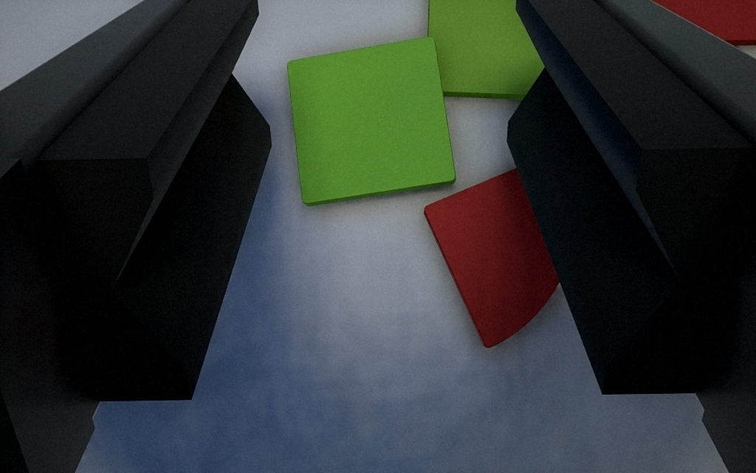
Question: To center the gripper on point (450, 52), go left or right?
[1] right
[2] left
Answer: [1]

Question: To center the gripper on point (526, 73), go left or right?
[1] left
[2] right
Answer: [2]

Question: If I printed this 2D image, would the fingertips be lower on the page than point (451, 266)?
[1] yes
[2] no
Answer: [2]

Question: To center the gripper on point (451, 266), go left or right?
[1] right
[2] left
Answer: [1]

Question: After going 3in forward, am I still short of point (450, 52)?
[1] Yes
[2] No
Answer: [2]

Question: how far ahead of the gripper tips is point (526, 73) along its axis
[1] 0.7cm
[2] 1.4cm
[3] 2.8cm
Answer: [3]

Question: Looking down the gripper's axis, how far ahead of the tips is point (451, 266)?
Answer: 0.6cm.

